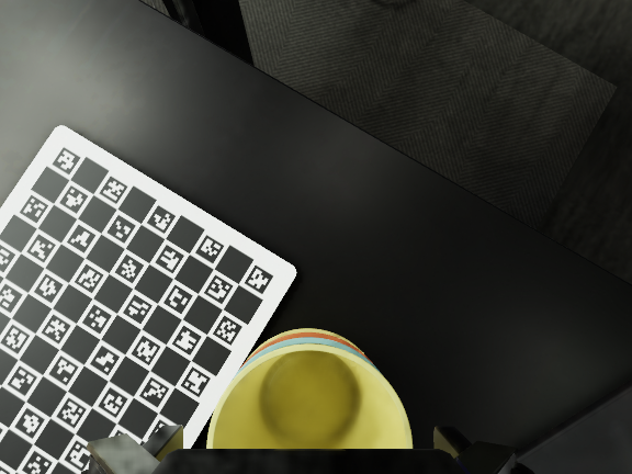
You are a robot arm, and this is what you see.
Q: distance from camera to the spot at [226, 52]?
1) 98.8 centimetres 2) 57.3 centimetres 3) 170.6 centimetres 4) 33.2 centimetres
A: 4
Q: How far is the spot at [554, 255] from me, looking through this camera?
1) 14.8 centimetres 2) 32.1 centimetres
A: 2
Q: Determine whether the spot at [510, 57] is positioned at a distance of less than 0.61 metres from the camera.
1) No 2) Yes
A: 1
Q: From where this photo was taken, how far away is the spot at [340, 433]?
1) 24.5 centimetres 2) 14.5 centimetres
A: 1
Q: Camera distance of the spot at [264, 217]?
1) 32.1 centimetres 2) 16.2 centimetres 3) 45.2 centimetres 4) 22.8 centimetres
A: 1
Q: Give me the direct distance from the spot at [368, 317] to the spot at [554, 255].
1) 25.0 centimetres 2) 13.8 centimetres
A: 2
